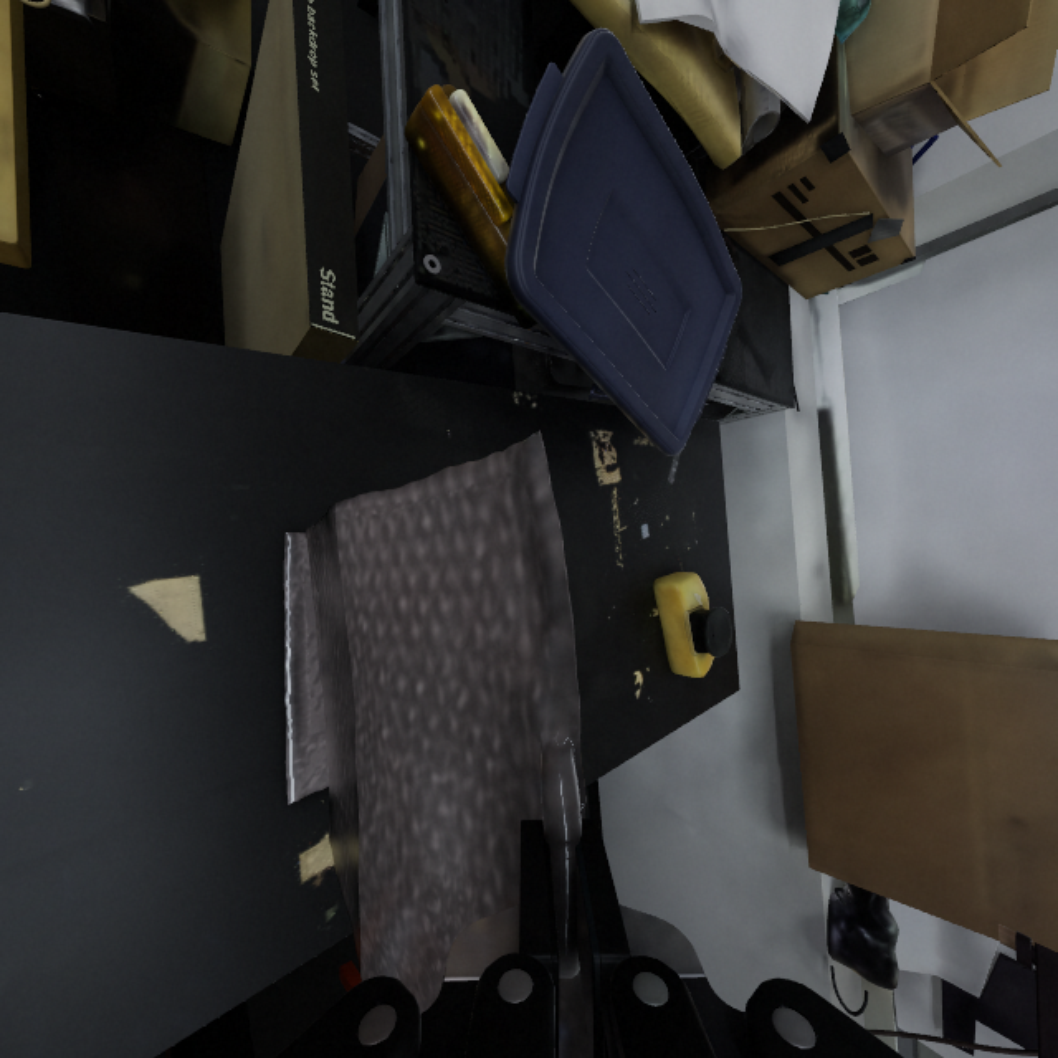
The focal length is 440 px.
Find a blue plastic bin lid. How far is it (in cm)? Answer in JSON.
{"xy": [581, 235], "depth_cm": 40.7}
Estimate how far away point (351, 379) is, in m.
0.396
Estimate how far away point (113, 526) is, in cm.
29.5
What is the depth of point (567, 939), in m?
0.095
